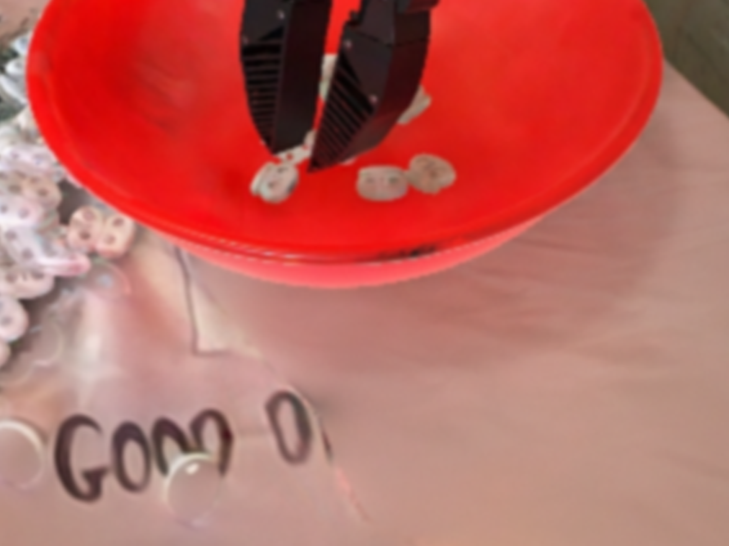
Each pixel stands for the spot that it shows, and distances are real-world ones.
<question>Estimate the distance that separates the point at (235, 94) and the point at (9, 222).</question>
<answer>5.2 inches.</answer>
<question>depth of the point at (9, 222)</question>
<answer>13.4 inches.</answer>
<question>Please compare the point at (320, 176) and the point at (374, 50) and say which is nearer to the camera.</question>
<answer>The point at (374, 50).</answer>
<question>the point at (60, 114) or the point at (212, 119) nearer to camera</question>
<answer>The point at (60, 114).</answer>
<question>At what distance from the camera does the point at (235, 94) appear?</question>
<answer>16.3 inches.</answer>
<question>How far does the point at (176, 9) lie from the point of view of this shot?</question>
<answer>15.9 inches.</answer>
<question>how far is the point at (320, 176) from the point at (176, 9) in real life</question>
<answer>4.5 inches.</answer>
